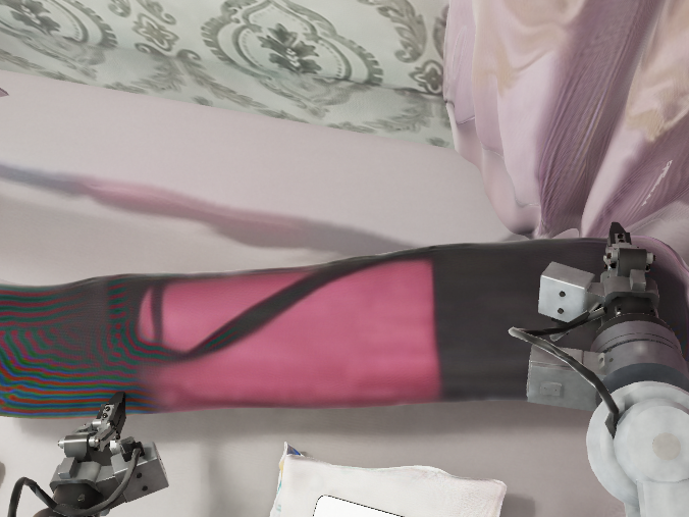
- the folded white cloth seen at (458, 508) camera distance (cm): 88.7
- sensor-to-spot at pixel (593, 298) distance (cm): 69.8
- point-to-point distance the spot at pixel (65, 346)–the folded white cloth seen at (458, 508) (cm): 47.7
